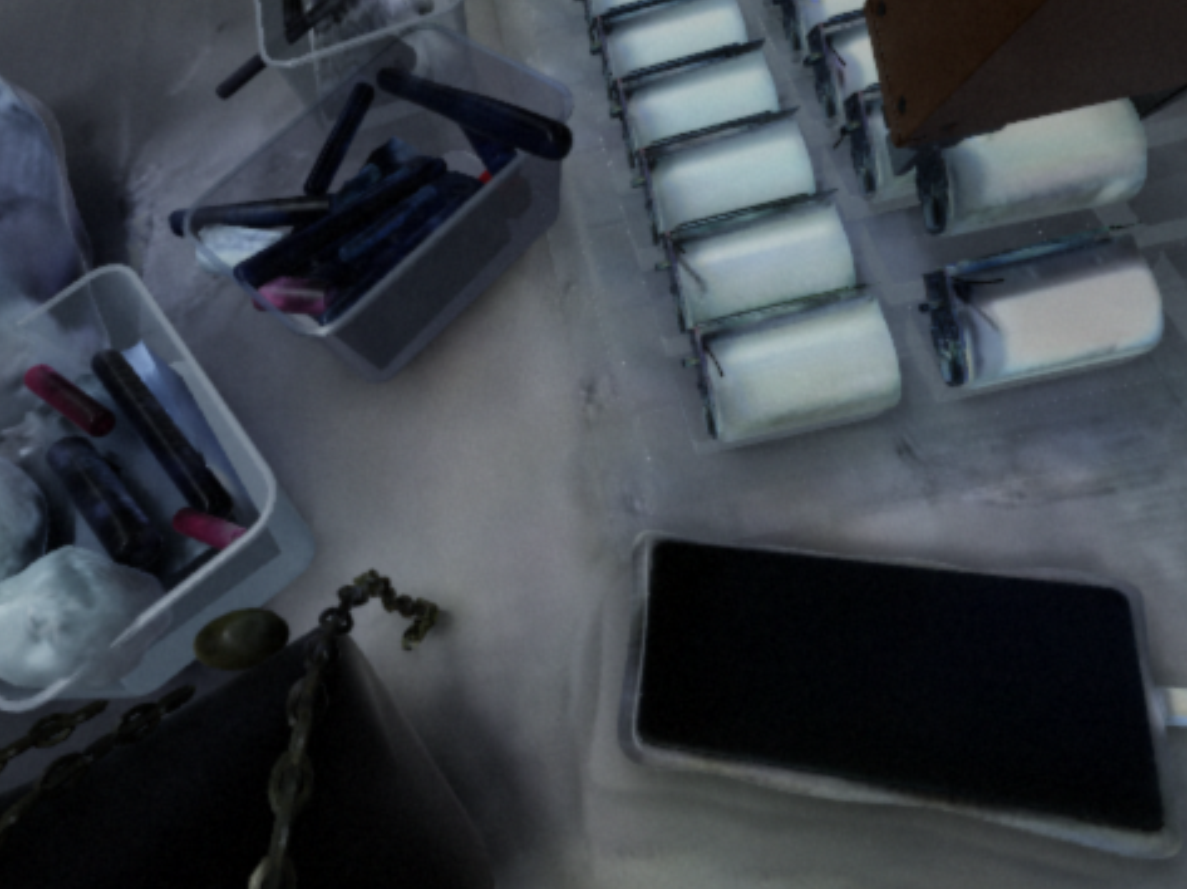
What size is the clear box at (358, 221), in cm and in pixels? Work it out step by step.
Physical size ~ 15.9 cm
Edges: (266, 310), (524, 65)
Size in pixels = sqrt((524 - 266)**2 + (310 - 65)**2) = 356 px
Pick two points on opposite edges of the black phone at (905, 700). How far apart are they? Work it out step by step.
Physical size ~ 7.7 cm
Edges: (896, 803), (919, 560)
Size in pixels = sqrt((919 - 896)**2 + (803 - 560)**2) = 244 px
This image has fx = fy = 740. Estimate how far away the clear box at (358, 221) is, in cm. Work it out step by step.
Depth = focal length * physical size / size in pixels = 740 * 15.9 / 356 = 33.1 cm
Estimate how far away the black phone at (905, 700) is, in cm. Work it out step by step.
Depth = focal length * physical size / size in pixels = 740 * 7.7 / 244 = 23.4 cm
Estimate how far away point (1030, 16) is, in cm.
14.3
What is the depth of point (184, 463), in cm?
28.2
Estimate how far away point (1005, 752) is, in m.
0.225
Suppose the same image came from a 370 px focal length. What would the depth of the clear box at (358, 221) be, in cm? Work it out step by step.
Depth = focal length * physical size / size in pixels = 370 * 15.9 / 356 = 16.5 cm
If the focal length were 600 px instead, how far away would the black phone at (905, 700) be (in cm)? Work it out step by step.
Depth = focal length * physical size / size in pixels = 600 * 7.7 / 244 = 18.9 cm
